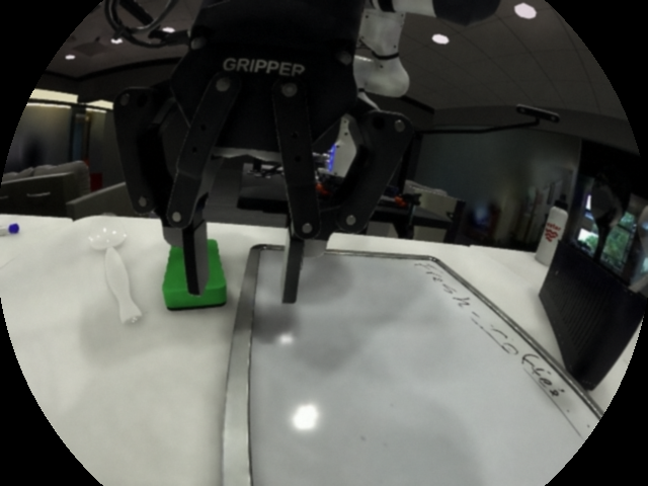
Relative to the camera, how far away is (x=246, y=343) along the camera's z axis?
0.12 metres

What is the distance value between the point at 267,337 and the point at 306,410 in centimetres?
5.8

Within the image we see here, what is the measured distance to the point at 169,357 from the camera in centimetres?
11.0

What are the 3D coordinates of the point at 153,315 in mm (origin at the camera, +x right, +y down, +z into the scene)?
(-136, 58, 138)

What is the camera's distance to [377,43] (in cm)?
41.2

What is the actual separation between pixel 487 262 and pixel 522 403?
0.39m

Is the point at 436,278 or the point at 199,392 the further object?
the point at 436,278

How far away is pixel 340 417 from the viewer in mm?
92

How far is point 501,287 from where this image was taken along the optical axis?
29.8cm

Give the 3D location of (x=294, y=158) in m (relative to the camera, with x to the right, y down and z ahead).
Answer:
(-0.011, -0.032, 0.080)

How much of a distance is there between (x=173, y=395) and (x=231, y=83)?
6.12 inches

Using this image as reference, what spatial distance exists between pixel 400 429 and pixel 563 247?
0.39 metres

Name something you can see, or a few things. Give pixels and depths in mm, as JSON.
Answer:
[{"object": "black utensil holder", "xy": [563, 305], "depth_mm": 176}, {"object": "white bottle", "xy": [545, 253], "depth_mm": 517}, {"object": "clear spoon", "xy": [114, 234], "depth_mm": 218}]

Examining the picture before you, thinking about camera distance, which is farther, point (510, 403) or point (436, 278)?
point (436, 278)

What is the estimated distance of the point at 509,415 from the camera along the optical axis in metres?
0.08

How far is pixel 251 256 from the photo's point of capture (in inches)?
9.30

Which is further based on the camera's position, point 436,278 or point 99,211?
point 99,211

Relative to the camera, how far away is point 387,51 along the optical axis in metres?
0.43
